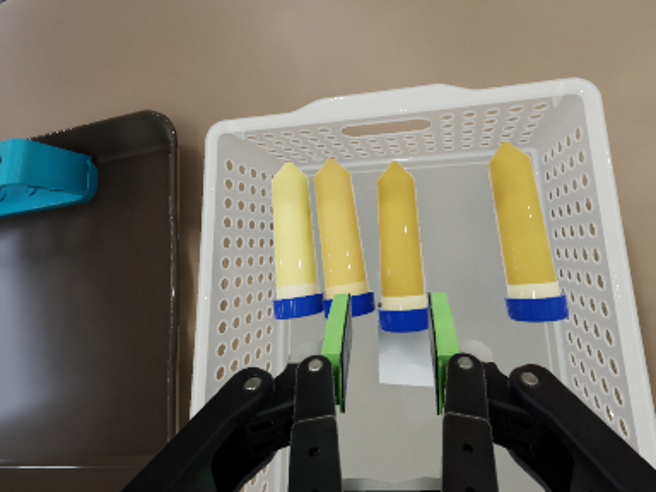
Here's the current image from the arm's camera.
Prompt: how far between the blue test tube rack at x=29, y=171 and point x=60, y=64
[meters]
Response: approx 0.158 m

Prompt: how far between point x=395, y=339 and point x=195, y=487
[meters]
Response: approx 0.158 m

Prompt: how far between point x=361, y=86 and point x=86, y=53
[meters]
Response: approx 0.301 m

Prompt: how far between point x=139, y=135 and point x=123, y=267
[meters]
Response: approx 0.113 m

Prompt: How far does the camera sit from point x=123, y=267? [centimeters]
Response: Maybe 32.6 cm.

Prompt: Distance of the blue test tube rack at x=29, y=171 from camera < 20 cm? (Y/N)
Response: N

